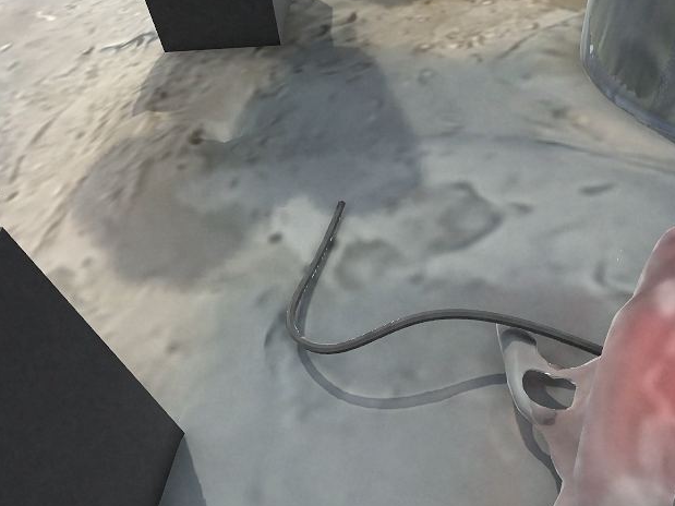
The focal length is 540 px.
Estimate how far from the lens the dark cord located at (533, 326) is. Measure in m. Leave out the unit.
0.301
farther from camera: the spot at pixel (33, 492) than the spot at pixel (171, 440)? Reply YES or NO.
NO
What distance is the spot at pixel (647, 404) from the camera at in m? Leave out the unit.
0.239
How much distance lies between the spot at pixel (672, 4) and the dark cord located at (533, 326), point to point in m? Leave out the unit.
0.245
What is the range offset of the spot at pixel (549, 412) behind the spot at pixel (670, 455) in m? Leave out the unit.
0.054
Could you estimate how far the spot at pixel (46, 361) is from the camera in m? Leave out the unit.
0.209
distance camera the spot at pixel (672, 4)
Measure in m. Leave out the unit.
0.370
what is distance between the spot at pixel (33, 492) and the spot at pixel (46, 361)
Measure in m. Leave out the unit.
0.049
